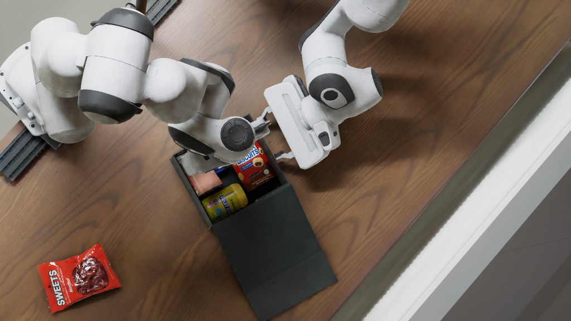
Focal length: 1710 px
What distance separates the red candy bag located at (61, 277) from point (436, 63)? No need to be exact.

1.0 metres

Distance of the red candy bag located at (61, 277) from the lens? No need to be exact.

3.7 metres

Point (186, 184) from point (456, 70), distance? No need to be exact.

0.7 metres

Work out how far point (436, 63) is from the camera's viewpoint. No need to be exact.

4.0 metres

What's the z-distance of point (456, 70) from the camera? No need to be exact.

4.0 metres

